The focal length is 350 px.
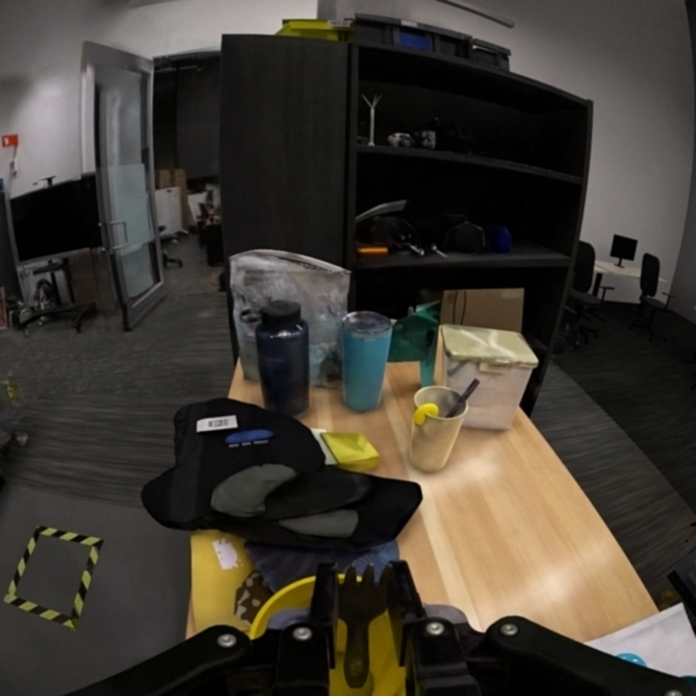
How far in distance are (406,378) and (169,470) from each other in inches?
20.19

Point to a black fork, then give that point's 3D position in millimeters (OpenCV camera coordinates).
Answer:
(358, 600), at (4, 104, 120)

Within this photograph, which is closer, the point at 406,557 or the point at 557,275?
the point at 406,557

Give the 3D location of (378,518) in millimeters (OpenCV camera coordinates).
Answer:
(39, 212, 406)

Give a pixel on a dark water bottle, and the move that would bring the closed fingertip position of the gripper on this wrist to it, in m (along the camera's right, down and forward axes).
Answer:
[288, 359], offset (-0.101, -0.069, 0.451)

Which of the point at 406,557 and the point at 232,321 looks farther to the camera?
the point at 232,321

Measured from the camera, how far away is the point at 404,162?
1417 mm

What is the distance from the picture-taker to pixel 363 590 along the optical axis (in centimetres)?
11.8

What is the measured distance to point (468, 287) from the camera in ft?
5.676

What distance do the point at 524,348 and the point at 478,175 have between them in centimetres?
125.5

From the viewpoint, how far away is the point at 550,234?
137.1 centimetres

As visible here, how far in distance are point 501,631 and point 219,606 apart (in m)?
0.383

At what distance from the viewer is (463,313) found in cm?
137.4

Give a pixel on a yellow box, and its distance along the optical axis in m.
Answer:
[359, 457], 0.518 m

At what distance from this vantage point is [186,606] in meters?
1.059

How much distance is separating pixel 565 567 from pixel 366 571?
17.16 inches

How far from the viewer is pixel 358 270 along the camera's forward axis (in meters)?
1.203

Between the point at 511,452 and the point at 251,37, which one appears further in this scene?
the point at 251,37

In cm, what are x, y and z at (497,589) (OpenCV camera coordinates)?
(18.6, 29.9, 34.0)

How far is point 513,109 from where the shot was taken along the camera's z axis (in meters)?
1.310
